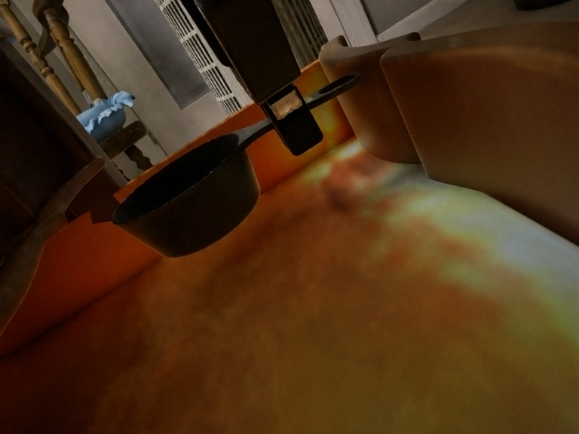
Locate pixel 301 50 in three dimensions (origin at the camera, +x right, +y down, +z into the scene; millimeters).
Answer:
(13, -189, 474)

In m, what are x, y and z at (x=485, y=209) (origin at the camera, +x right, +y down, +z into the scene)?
(0.099, -0.004, 0.210)

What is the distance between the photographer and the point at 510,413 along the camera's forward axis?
0.132 metres

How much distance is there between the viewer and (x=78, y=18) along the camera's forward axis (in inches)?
59.85

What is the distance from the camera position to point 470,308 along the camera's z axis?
6.68 inches

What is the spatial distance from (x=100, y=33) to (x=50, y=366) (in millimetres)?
1554

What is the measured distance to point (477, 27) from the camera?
55.68 inches

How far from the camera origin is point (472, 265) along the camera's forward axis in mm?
186

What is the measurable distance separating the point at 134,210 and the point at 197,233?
0.211 feet

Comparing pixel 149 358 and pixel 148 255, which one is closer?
pixel 149 358

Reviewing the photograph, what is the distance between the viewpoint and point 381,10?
1.722 meters

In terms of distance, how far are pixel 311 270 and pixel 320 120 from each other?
161mm

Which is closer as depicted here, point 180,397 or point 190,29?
point 180,397

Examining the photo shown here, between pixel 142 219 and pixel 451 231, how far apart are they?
0.161m

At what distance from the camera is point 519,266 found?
0.569ft

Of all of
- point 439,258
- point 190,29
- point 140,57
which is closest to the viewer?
point 439,258

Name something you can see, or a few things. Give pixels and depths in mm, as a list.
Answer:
- wooden chair (73, 57): 909 mm
- black measuring cup (194, 209): 224 mm

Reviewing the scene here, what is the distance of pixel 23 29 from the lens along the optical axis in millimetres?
1081
